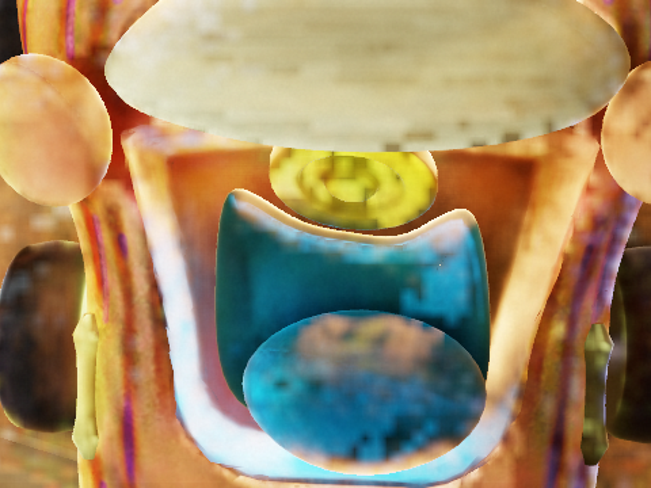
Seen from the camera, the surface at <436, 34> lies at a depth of 8.3 centimetres.
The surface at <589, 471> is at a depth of 10.4 centimetres.
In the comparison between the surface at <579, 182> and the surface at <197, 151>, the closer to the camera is the surface at <579, 182>.
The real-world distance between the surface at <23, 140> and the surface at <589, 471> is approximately 7.1 centimetres.
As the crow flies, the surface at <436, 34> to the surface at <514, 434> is 4.4 centimetres.
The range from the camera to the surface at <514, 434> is 9.9 centimetres.
